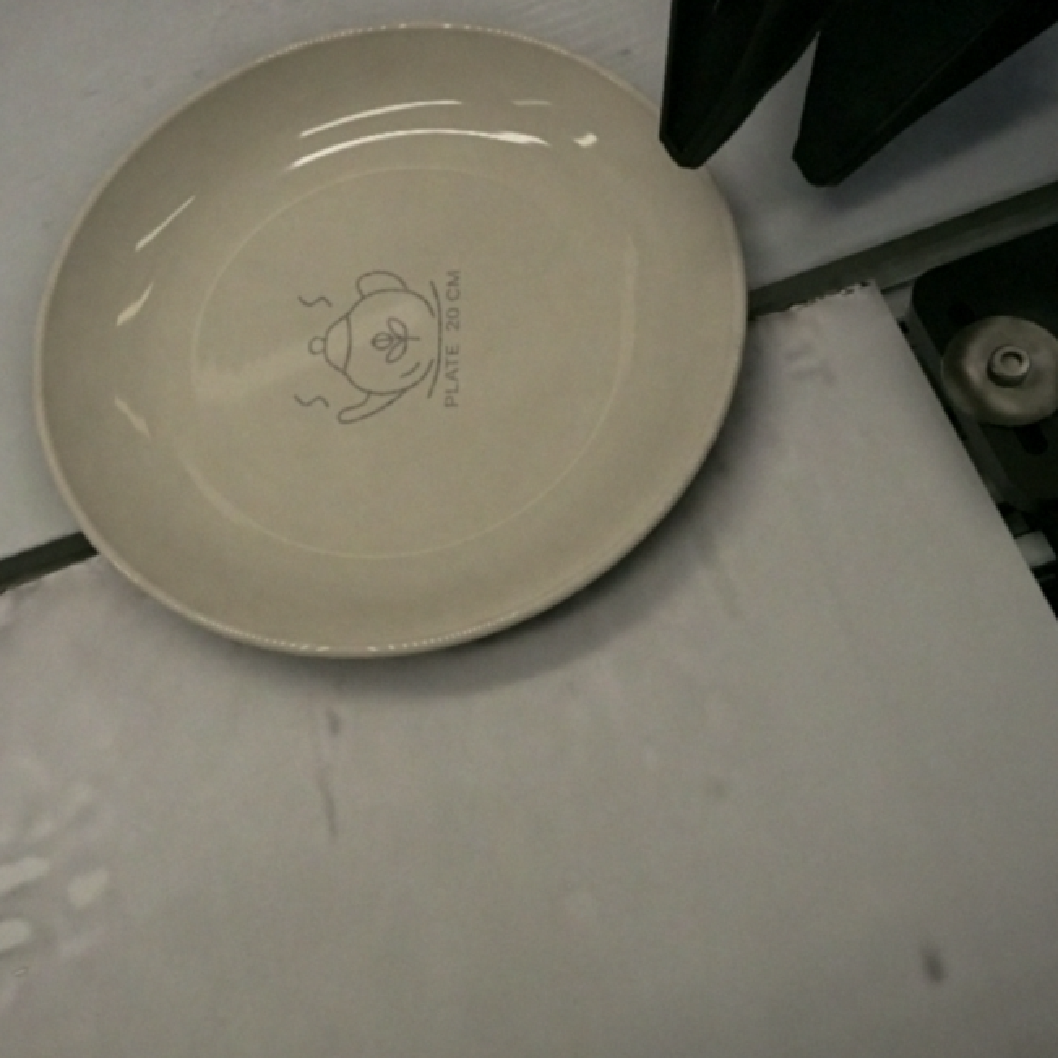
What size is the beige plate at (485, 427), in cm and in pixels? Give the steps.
Actual size ≈ 19.9 cm
Edges: (63, 502), (714, 176)
Apparent size = √((714 − 63)² + (502 − 176)²) = 728 px
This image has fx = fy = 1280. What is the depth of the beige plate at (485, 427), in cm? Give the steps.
Depth = focal length × actual size ÷ apparent size = 1280 × 19.9 ÷ 728 = 35.0 cm
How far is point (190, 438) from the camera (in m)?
0.37
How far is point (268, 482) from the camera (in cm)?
35.9
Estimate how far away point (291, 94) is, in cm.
39.8
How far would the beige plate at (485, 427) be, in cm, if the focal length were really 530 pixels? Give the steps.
Depth = focal length × actual size ÷ apparent size = 530 × 19.9 ÷ 728 = 14.5 cm
